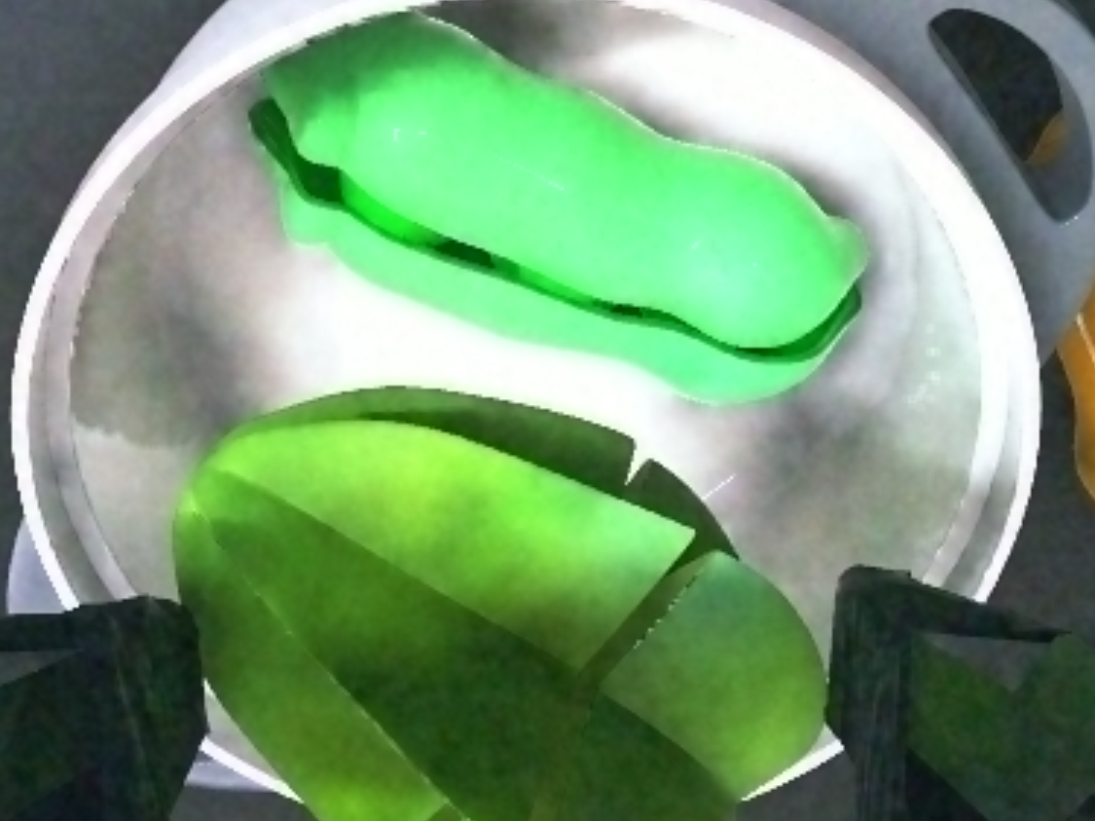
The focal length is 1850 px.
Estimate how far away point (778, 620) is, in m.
0.165
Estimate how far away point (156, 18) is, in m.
0.238
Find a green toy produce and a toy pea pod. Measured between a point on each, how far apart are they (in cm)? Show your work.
Green toy produce: at (410, 676), depth: about 15.6 cm
Toy pea pod: at (713, 211), depth: about 22.7 cm
Gap across the image: about 6.0 cm
Depth gap = 22.7 - 15.6 = 7.1 cm
Total distance = sqrt(gap across the image^2 + depth gap^2) = sqrt(6.0^2 + 7.1^2) = 9.3 cm
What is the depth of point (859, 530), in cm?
25.1
